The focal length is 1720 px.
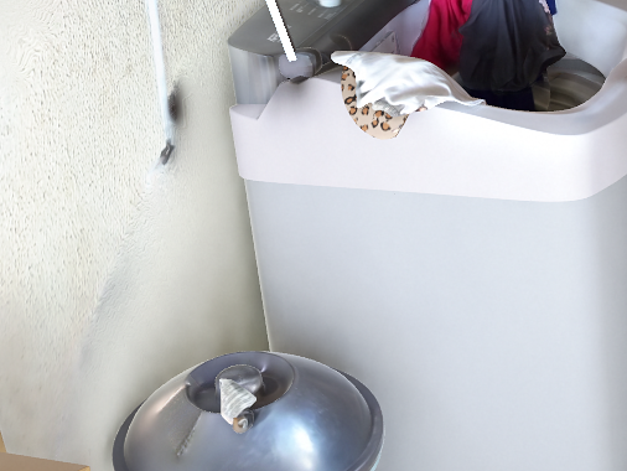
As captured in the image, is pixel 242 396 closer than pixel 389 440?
Yes

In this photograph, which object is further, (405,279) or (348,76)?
(405,279)

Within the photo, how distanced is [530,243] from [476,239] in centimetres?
9.8

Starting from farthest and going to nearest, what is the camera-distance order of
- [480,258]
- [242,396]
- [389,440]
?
[389,440]
[480,258]
[242,396]

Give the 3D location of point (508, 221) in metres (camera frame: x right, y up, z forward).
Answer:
(0.331, 0.024, 2.920)

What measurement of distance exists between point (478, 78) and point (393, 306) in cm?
54.6

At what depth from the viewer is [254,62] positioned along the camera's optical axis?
302.3cm

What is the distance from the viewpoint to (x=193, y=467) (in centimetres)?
274.5

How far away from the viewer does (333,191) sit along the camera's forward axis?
304.3 cm

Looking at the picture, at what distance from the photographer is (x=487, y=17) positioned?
3347 millimetres

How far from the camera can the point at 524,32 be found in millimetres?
3340

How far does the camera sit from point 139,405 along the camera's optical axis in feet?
9.880

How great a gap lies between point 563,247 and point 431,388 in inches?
16.00

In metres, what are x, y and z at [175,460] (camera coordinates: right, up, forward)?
(-0.222, -0.361, 2.765)

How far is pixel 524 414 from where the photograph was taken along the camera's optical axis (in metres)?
3.080

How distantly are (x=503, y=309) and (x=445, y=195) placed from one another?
0.229 m

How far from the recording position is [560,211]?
2878 millimetres

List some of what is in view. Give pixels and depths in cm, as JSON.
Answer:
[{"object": "white garment", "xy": [413, 84], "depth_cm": 284.1}, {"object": "dark grey garment", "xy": [490, 45], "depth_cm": 334.5}, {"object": "grey bin lid", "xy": [252, 414], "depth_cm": 275.3}]
